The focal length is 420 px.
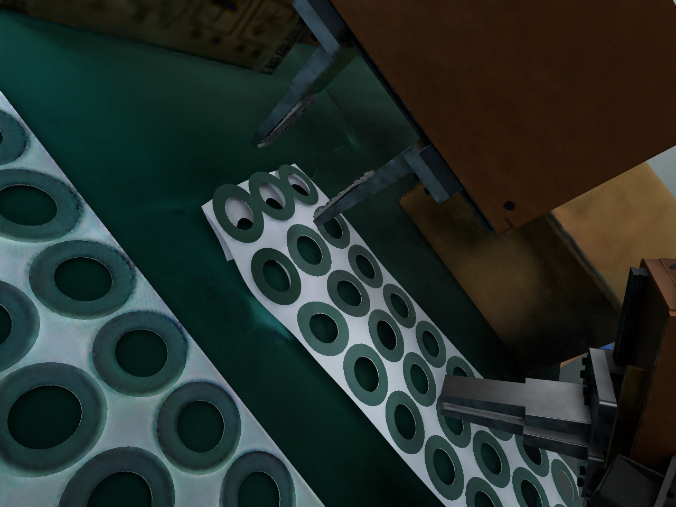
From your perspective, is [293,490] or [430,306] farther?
[430,306]

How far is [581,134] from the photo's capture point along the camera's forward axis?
149 millimetres

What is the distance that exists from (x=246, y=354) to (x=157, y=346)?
39 millimetres

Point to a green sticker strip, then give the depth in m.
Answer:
[59, 353], 0.132 m

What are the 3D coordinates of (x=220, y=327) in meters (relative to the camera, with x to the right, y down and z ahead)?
(-0.050, 0.032, 0.179)

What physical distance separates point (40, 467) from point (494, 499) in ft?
0.73

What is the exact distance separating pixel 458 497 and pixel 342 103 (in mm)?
332

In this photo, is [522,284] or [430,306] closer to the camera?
[430,306]

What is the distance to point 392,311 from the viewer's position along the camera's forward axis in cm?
26.1

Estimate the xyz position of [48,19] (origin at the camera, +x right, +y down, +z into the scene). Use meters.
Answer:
(-0.141, -0.114, 0.203)

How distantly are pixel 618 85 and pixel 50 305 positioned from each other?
20.2 cm

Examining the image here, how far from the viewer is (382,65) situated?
0.541 ft

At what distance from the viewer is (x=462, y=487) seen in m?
0.22

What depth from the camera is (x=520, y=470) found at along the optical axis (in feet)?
0.86

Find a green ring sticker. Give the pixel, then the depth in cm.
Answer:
[270,211], 22.8 cm

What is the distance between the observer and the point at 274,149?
27.9 cm

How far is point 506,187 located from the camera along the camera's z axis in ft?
0.55

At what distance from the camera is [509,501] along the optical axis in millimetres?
241

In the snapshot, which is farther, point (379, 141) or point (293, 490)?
point (379, 141)
